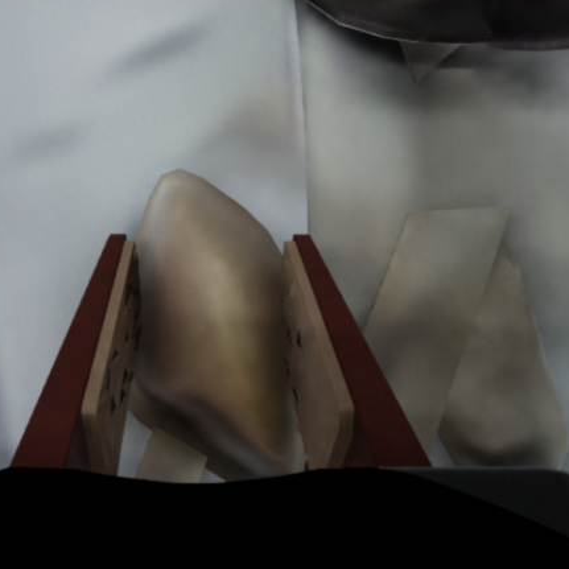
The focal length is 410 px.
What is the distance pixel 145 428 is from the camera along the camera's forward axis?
10.1 centimetres

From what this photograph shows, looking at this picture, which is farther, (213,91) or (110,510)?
(213,91)

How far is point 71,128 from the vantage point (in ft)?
0.294

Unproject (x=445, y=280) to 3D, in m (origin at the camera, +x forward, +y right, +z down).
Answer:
(0.112, 0.037, -0.003)

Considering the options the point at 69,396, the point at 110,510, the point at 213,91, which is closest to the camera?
the point at 110,510

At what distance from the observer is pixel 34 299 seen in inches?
3.63

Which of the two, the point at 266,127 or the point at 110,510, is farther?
the point at 266,127

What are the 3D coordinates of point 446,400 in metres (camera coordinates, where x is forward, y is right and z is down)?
(0.114, 0.035, 0.024)

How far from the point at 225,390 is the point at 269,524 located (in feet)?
0.212

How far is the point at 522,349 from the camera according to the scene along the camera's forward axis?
113 mm

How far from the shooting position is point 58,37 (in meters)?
0.086

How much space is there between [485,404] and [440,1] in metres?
0.094

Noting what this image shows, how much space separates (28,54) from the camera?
85mm

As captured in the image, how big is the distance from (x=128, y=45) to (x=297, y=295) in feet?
0.247

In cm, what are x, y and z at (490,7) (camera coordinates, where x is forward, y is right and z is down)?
(9.8, 4.8, -6.6)

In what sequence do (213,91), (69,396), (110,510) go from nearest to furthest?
(110,510) < (69,396) < (213,91)

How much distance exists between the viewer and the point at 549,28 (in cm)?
9.0

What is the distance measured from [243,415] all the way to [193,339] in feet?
0.055

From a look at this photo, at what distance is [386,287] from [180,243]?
5.4 centimetres

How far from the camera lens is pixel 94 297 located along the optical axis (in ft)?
0.220

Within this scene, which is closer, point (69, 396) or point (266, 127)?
point (69, 396)

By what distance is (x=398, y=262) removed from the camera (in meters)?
0.109
